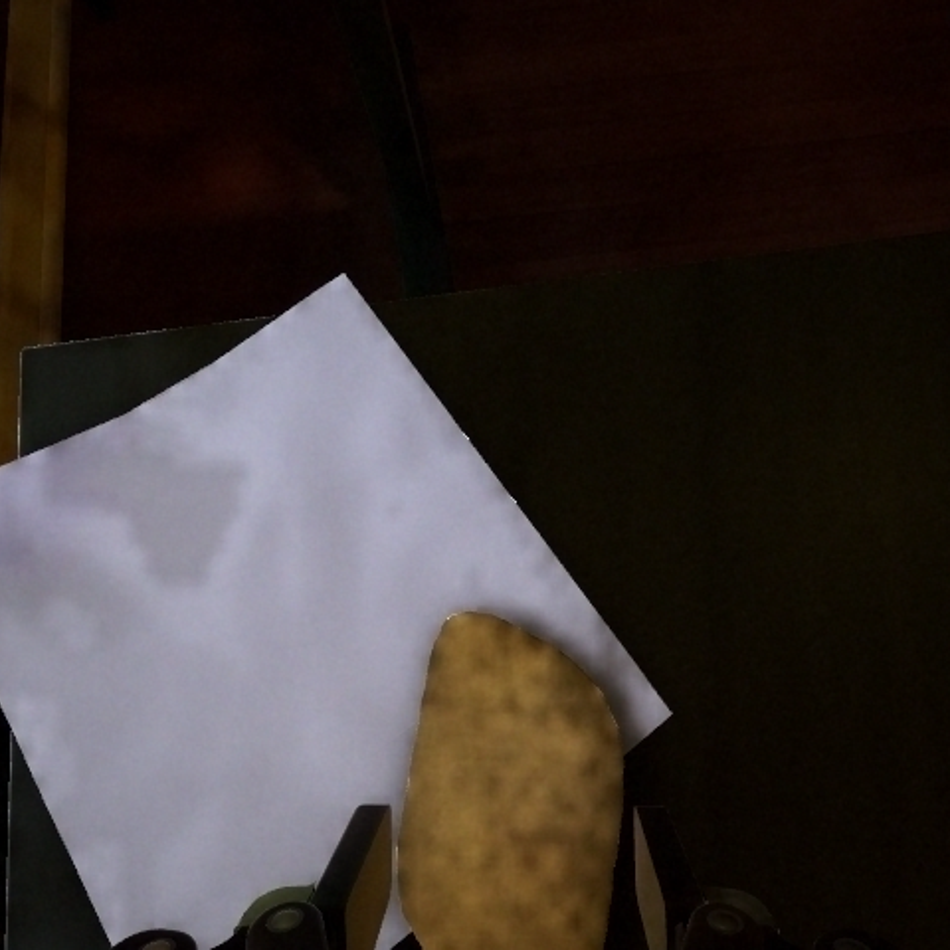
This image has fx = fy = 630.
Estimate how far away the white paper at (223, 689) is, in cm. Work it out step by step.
Real size: about 16.4 cm
Endpoints: (39, 791), (530, 520)
Size in the image = sqrt((530 - 39)^2 + (791 - 520)^2) = 561 px
Distance from the camera = focal length * real size / size in the image = 630 * 16.4 / 561 = 18.4 cm
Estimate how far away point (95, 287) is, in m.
1.023
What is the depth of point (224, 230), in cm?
104.5
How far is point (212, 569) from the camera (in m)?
0.197
